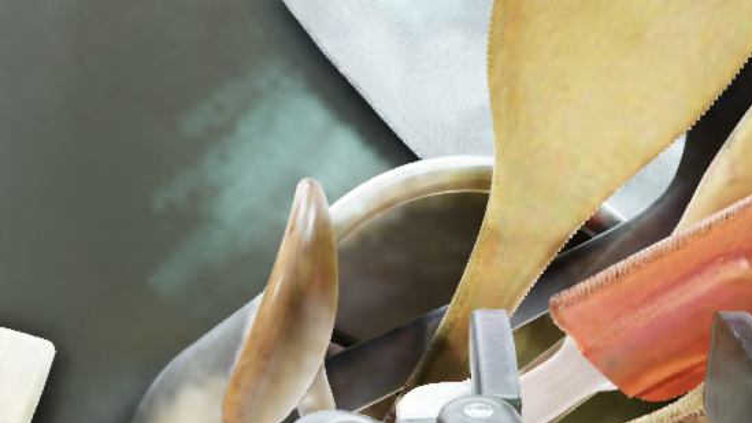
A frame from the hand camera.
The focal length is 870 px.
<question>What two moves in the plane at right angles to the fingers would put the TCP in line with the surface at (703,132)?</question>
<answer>right: 3.2 cm, up: 3.1 cm</answer>
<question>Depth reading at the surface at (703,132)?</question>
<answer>21.5 cm</answer>
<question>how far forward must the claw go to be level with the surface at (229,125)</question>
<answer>20.8 cm</answer>
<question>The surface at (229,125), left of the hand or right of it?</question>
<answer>left</answer>
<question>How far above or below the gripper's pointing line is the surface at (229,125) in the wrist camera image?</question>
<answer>up: 0.3 cm</answer>
